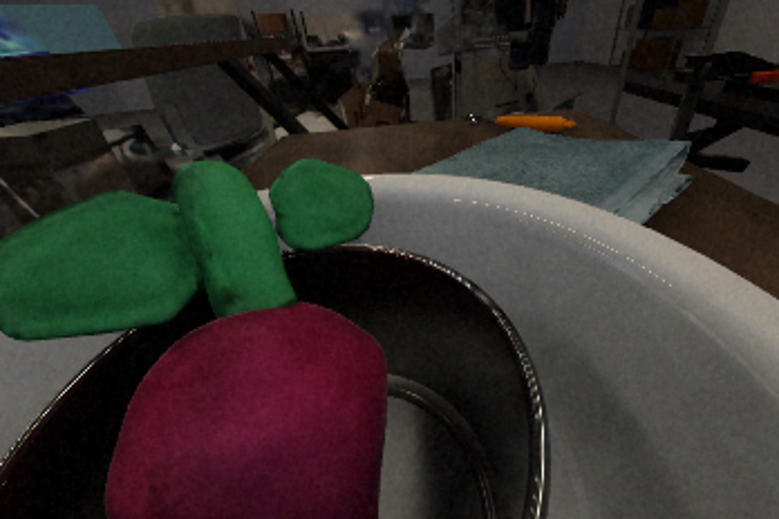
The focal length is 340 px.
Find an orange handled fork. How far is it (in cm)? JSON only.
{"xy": [542, 124], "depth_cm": 40.7}
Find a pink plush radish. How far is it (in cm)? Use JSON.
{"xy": [301, 390], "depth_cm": 6.9}
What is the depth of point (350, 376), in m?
0.076
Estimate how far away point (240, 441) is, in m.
0.061
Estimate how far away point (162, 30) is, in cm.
150.1
